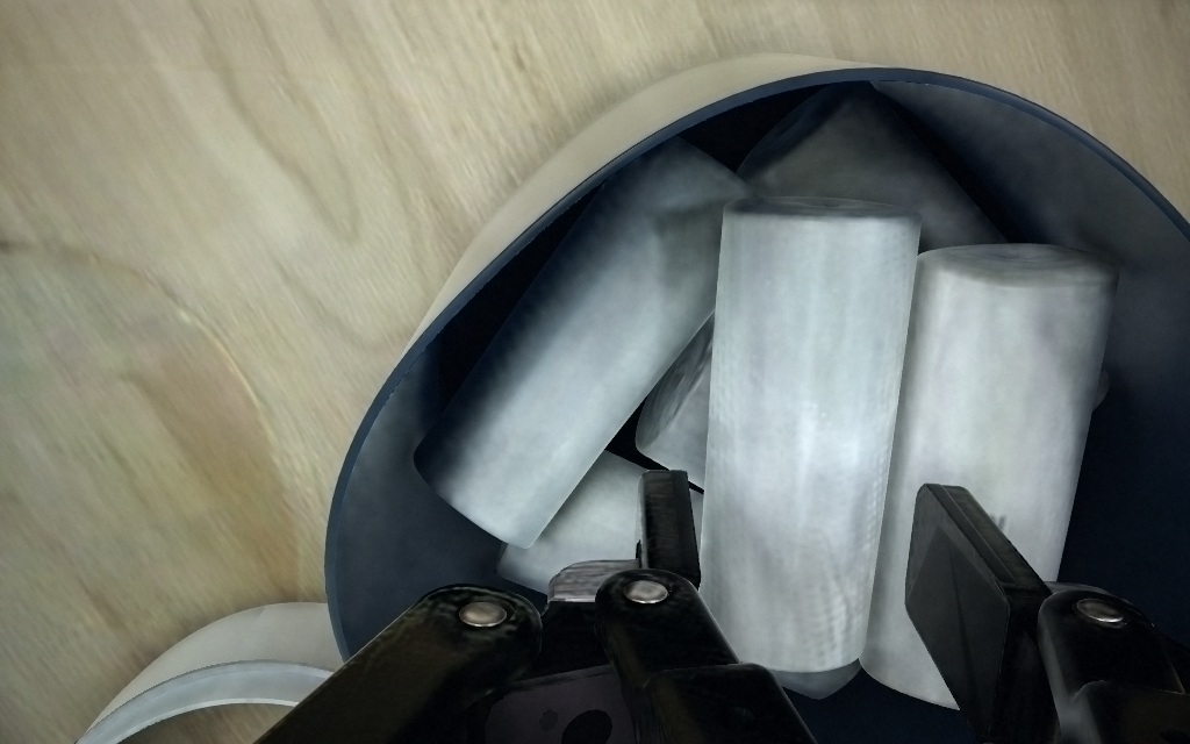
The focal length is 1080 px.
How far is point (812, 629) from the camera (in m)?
0.186
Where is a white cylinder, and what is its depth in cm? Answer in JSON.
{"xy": [819, 380], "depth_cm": 17.5}
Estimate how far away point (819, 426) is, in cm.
17.7
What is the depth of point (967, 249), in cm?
18.9
